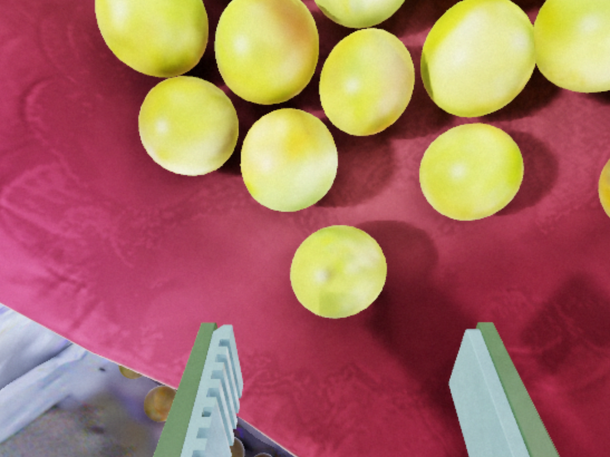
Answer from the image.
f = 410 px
lens-to-surface at (333, 340) distance:
15.7 cm
the round yellow-green fruit at (337, 272) / the surface at (399, 196) distance:
4.9 cm
depth at the surface at (506, 299):
14.8 cm
